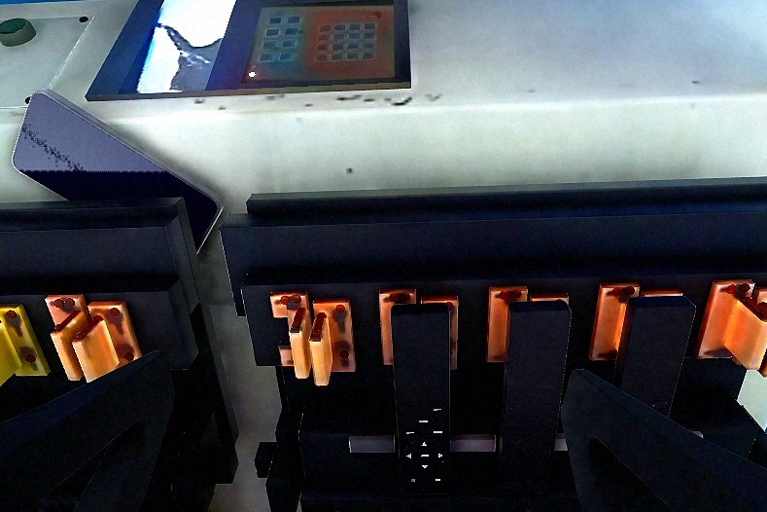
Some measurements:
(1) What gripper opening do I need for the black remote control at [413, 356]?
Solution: roughly 3.4cm
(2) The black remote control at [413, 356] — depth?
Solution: roughly 30.3cm
